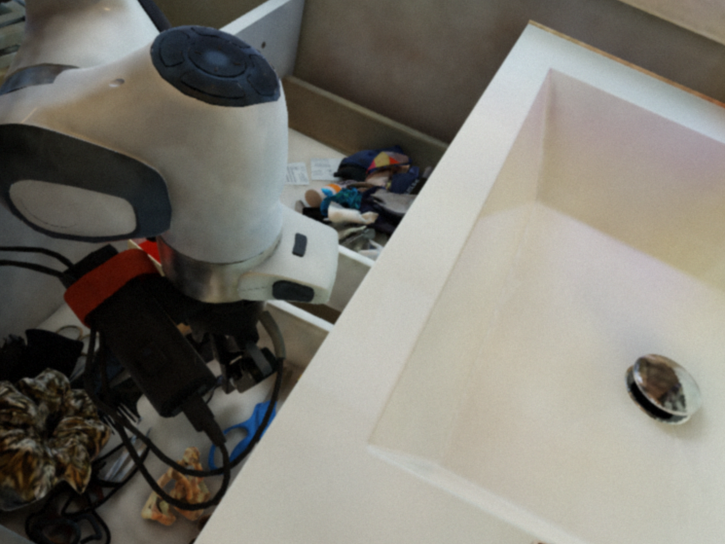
Please tell me whether the surface at [360, 290] or the scrunchie located at [6, 455] is farther from the camera.
It would be the scrunchie located at [6, 455].
Find how much deeper the surface at [647, 417] is than the surface at [252, 119] in this image.
I'd say 21.7 cm.
Could you estimate how far the surface at [436, 512] is from the camera?
32.0 cm or so.
Do you think the surface at [350, 76] or the surface at [335, 417] is closer to the camera?
Looks like the surface at [335, 417].
What's the distance from my viewpoint to the surface at [449, 501]?
Close to 32.6 cm.
